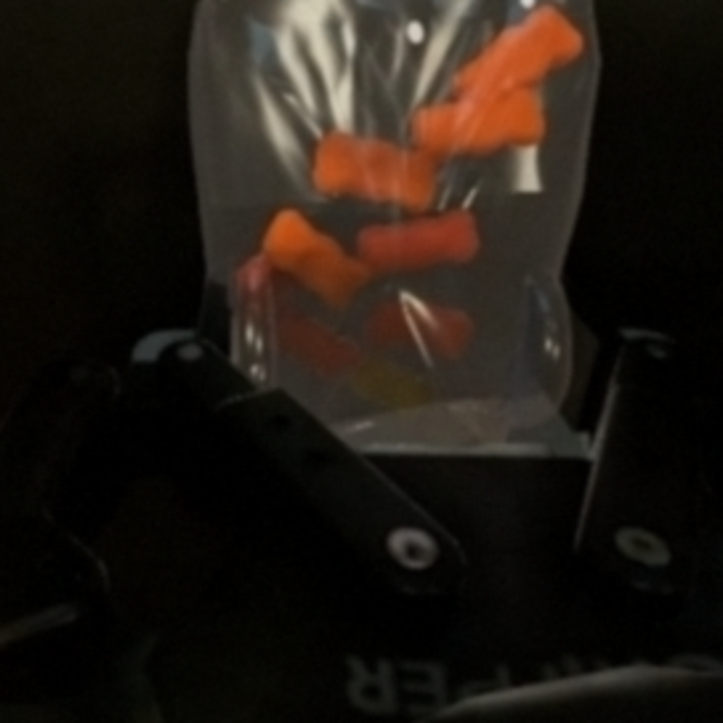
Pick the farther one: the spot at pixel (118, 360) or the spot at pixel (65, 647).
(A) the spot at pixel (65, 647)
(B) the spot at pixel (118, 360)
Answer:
(B)
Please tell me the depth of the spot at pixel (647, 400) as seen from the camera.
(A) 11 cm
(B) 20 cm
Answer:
(A)
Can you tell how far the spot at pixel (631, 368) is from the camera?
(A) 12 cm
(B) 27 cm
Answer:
(A)
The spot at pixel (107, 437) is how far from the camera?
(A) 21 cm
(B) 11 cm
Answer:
(B)
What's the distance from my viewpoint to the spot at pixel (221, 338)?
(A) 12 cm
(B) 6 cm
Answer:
(A)
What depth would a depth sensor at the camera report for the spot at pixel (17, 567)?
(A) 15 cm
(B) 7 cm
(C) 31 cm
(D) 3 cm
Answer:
(B)
